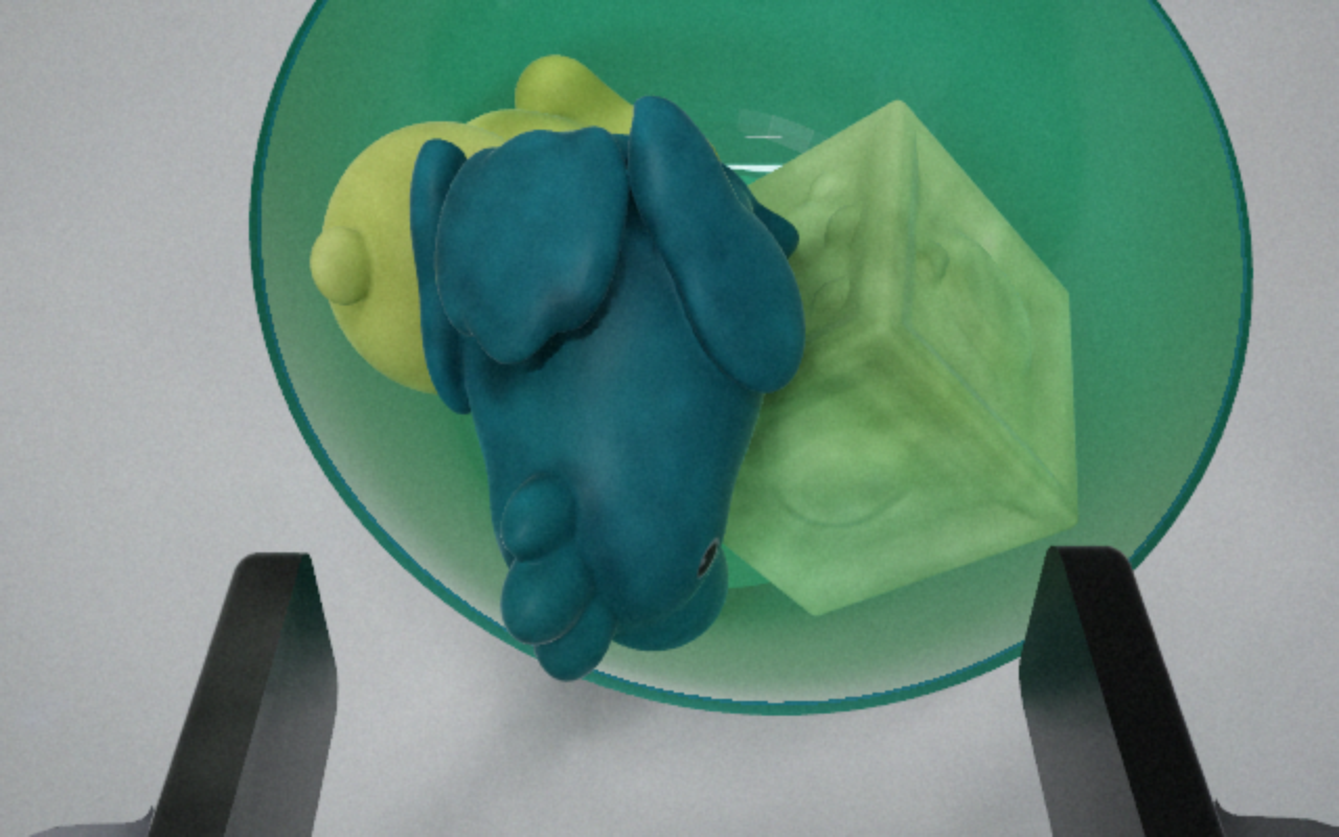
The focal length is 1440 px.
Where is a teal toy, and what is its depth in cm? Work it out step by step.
Position in the image: (630, 258)
Opposite edges: (578, 130), (681, 646)
Apparent size = √((681 − 578)² + (646 − 130)²) = 526 px
Physical size ≈ 7.4 cm
Depth = focal length × physical size / apparent size = 1440 × 7.4 / 526 = 20.3 cm
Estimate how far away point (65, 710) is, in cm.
27.0
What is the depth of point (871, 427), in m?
0.22
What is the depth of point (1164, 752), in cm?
11.0
